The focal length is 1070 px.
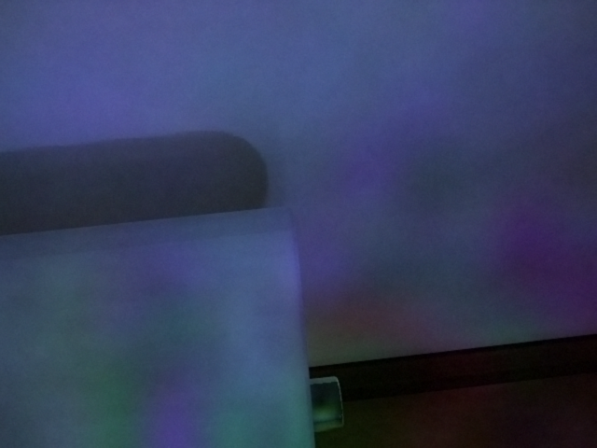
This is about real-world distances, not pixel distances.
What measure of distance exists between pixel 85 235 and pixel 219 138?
0.04 metres

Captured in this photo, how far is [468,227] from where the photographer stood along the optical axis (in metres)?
0.40

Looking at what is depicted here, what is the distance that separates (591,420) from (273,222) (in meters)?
0.58

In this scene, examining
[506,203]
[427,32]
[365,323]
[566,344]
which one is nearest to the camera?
[427,32]

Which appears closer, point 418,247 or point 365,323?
point 418,247

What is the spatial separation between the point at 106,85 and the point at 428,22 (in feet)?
0.24

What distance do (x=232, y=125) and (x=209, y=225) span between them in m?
0.03

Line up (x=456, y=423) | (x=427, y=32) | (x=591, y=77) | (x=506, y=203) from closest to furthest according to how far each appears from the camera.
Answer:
(x=427, y=32) < (x=591, y=77) < (x=506, y=203) < (x=456, y=423)

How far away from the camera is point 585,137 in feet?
1.05

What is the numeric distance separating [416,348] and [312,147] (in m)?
0.39

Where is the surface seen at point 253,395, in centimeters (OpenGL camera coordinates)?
(-1.0, -3.8, -24.1)

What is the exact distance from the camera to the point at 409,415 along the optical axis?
31.03 inches

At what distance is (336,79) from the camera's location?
0.843 ft

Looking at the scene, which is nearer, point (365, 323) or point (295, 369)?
point (295, 369)

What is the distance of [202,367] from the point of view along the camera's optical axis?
0.24 metres

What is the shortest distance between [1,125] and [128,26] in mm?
57

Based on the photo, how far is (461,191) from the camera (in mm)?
357

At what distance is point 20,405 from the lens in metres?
0.24

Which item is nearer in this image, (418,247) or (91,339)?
(91,339)

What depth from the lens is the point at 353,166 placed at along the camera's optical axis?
1.048 feet

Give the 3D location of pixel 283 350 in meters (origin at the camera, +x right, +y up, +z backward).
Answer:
(-0.004, -0.029, -0.244)

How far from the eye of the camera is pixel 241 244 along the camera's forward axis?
26.4 centimetres

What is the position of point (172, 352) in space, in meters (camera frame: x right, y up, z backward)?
(-0.029, -0.029, -0.244)
